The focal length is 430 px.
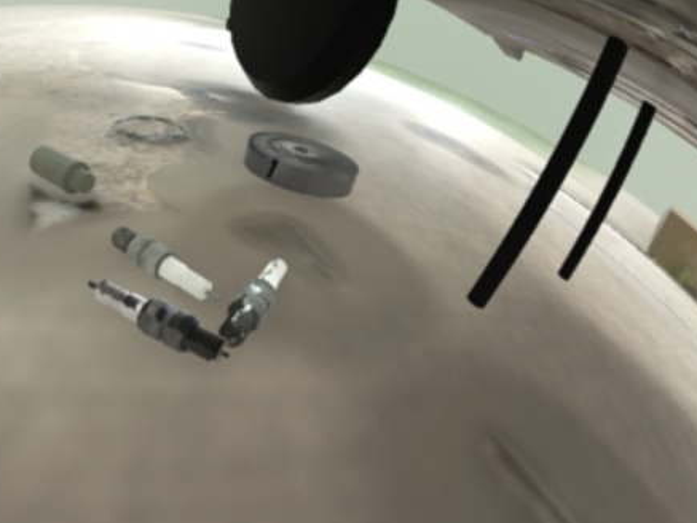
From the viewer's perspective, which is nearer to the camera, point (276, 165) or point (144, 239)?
point (144, 239)

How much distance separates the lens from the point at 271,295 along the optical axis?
0.725ft

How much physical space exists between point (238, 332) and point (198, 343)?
0.066 ft

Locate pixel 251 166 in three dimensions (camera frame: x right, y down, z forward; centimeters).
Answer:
(-9.0, -9.2, 40.0)

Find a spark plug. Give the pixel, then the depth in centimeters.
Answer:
(255, 292), 21.4 centimeters

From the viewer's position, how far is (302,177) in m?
0.386

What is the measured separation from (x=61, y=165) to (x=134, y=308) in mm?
159

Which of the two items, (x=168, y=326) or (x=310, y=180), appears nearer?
(x=168, y=326)

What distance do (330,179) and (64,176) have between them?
0.229 meters

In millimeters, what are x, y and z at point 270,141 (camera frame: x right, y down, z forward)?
(-76, -125, 427)

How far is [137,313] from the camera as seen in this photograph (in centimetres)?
17.8

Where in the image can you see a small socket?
[51, 163]

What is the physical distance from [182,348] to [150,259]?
0.062m

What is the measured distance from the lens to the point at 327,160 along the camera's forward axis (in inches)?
16.95

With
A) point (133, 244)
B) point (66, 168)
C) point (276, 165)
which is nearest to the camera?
point (133, 244)

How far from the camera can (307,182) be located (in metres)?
0.389

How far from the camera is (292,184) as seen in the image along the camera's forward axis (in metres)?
0.388

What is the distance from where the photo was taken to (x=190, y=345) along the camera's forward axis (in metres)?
0.176

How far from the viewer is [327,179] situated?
39.4 centimetres
